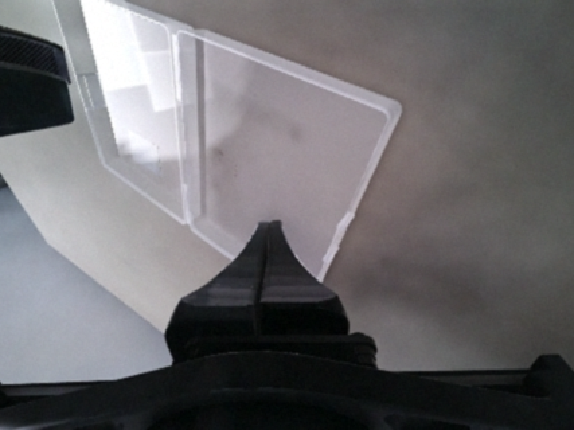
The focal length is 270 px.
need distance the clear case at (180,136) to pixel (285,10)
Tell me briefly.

7.3 centimeters

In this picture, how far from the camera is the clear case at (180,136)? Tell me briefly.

13.3 centimeters from the camera.

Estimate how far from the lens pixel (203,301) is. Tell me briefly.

The depth is 7.5 centimeters.

